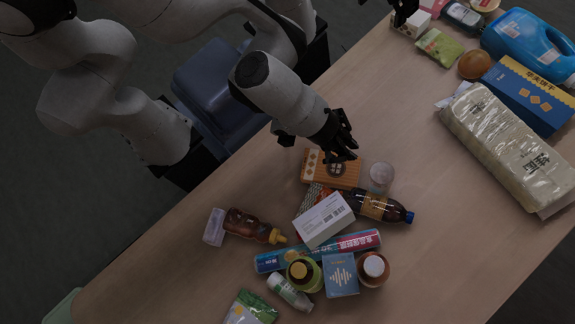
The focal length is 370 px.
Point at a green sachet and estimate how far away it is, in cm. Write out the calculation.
Position in the image: (445, 46)
Endpoints: (424, 35), (455, 57)
Apparent size = sqrt((455 - 424)^2 + (57 - 35)^2) = 38 px
Actual size ≈ 10.5 cm
Depth = focal length * actual size / apparent size = 370 * 10.5 / 38 = 102.2 cm
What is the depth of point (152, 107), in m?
0.88
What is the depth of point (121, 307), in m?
0.92
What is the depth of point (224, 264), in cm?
91.0
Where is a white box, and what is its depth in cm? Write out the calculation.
Position in the image: (327, 222)
Endpoints: (300, 236), (347, 204)
Apparent size = sqrt((347 - 300)^2 + (236 - 204)^2) = 57 px
Actual size ≈ 12.5 cm
Depth = focal length * actual size / apparent size = 370 * 12.5 / 57 = 81.1 cm
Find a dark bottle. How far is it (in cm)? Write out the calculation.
Position in the image: (465, 22)
Endpoints: (444, 6), (479, 27)
Apparent size = sqrt((479 - 444)^2 + (27 - 6)^2) = 41 px
Actual size ≈ 11.3 cm
Depth = focal length * actual size / apparent size = 370 * 11.3 / 41 = 102.0 cm
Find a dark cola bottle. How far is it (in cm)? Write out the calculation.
Position in the image: (365, 203)
Endpoints: (348, 197), (407, 216)
Apparent size = sqrt((407 - 348)^2 + (216 - 197)^2) = 62 px
Actual size ≈ 13.9 cm
Depth = focal length * actual size / apparent size = 370 * 13.9 / 62 = 83.0 cm
